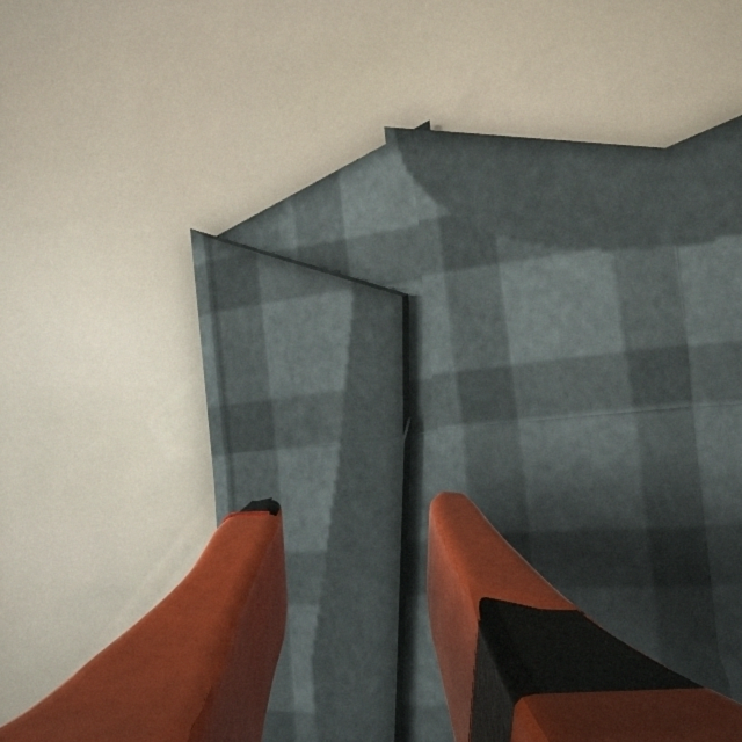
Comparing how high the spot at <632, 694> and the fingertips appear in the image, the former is lower.
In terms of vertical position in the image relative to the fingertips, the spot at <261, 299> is further up.
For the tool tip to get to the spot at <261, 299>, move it 2.4cm left, 3.1cm up and 6.4cm forward.
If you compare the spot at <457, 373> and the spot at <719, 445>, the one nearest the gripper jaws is the spot at <457, 373>.
